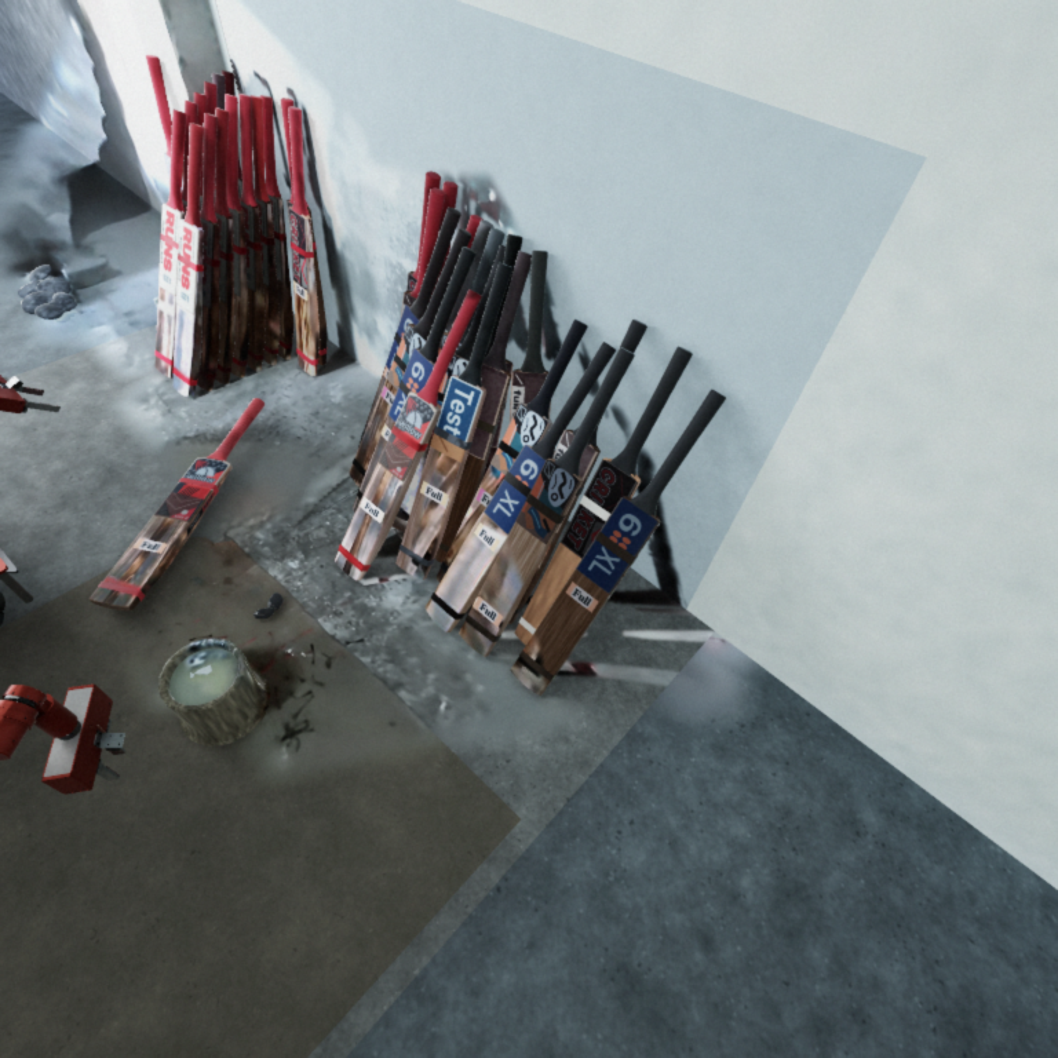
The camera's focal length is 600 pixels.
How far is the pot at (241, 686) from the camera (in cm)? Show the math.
Real span ≈ 25.6 cm
Edges: (181, 648), (246, 735)
Span in the image = √((246 − 181)² + (735 − 648)²) = 109 px
Distance from the camera = focal length × real span / span in the image = 600 × 25.6 / 109 = 140.9 cm
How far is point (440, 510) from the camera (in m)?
1.655
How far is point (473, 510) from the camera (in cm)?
164.7
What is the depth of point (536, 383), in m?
1.520
